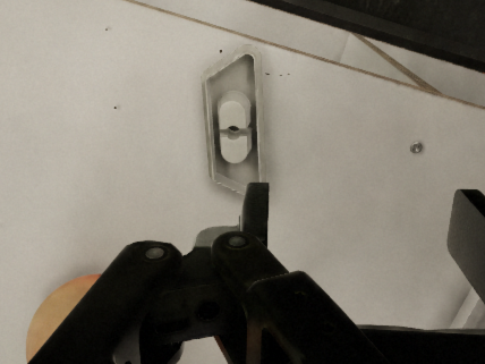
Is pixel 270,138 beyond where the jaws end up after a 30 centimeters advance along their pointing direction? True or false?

False

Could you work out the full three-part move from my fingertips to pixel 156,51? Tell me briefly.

Roughly 9.3 centimeters left, 3.0 centimeters up and 13.9 centimeters forward.

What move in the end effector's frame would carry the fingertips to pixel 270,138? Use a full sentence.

The gripper should go 2.8 centimeters left, 2.1 centimeters down and 13.9 centimeters forward.

